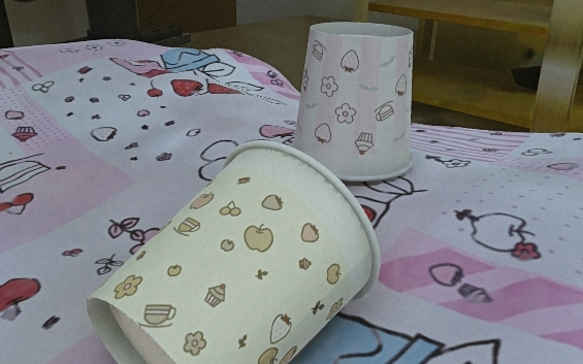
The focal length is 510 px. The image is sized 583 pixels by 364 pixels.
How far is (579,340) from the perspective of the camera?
162 millimetres

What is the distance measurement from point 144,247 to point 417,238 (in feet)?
0.392

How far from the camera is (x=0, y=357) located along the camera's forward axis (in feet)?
0.620

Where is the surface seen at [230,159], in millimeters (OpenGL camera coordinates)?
(-23, 8, -187)

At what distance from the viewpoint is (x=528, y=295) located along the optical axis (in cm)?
18.3

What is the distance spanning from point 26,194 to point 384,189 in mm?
208

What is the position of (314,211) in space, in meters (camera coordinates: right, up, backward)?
(0.007, -0.009, -0.155)

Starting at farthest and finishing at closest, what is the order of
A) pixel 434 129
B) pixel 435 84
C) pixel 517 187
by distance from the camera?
pixel 435 84
pixel 434 129
pixel 517 187

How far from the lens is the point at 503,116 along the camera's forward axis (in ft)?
4.767

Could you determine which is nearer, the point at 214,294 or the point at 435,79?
the point at 214,294

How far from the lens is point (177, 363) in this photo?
4.89 inches

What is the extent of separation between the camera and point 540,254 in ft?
0.651

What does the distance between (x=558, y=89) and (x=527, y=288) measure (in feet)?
4.303

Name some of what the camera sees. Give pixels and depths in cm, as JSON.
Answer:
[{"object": "pink print paper cup", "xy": [376, 88], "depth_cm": 24.8}, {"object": "yellow print paper cup", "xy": [169, 322], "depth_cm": 12.8}]

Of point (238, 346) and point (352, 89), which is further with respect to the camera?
point (352, 89)

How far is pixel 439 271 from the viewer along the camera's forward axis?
0.671 ft

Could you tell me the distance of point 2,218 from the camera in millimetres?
277

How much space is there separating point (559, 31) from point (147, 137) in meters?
1.255
